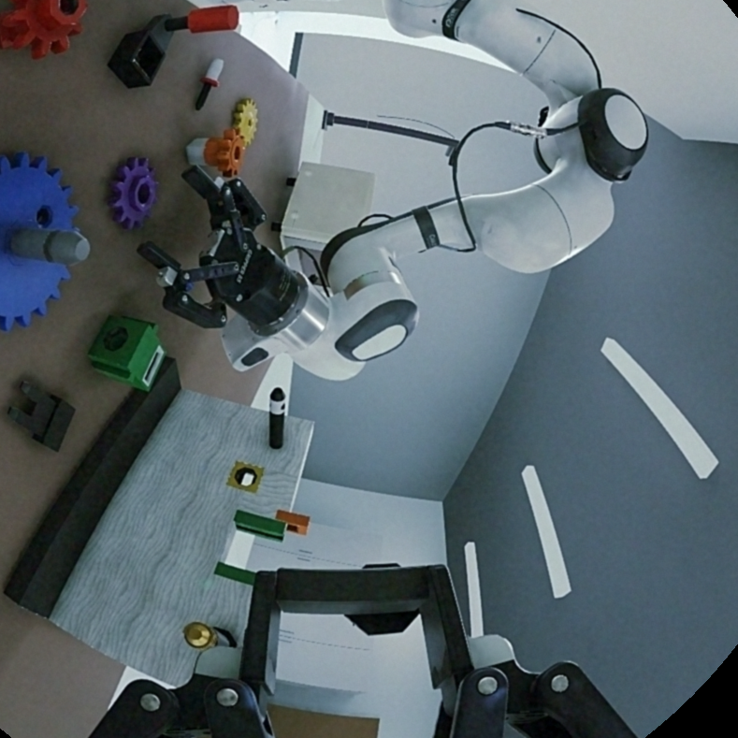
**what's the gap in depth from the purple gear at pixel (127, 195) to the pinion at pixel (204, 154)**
8.1 cm

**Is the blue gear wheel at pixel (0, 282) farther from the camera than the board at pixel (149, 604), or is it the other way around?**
the board

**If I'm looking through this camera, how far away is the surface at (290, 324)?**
36.4 cm

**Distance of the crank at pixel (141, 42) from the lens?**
13.9 cm

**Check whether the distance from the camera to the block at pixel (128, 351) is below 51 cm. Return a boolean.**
true

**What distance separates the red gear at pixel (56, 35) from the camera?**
6.7 cm

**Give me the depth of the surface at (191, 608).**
22.7 cm

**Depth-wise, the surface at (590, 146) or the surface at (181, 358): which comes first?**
the surface at (590, 146)

